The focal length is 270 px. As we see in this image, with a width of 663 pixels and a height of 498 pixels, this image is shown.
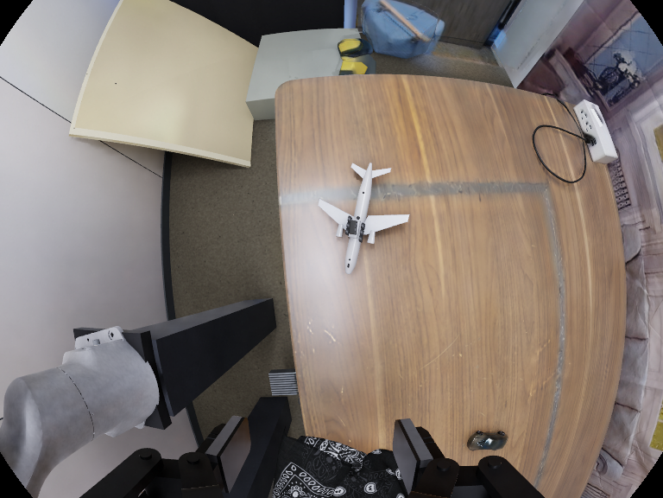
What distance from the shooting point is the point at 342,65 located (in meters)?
1.09

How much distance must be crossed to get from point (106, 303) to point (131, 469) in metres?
1.05

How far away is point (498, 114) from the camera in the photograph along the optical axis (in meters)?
0.38

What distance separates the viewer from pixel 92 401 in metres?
0.20

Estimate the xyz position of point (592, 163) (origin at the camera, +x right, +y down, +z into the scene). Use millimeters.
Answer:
(579, -188, 369)

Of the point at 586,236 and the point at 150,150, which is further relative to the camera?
the point at 150,150

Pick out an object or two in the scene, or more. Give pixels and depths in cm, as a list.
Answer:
- blue container [419,25]: 100.5 cm
- toy airplane [375,221]: 33.4 cm
- white power box [592,130]: 34.3 cm
- toy car [497,439]: 30.5 cm

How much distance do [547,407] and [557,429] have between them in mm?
88

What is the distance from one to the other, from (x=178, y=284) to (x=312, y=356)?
1168 millimetres

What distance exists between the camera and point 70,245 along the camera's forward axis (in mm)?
590

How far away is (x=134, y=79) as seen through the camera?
2.380ft

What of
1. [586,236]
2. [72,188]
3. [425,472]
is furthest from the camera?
[72,188]

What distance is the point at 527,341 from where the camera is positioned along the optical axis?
0.34 m

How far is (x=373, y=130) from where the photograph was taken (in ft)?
1.23

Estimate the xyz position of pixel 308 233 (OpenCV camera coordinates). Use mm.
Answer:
(-31, -22, 362)

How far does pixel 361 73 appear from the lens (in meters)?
1.07

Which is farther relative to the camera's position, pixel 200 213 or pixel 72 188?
pixel 200 213

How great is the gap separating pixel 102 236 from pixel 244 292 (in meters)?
0.70
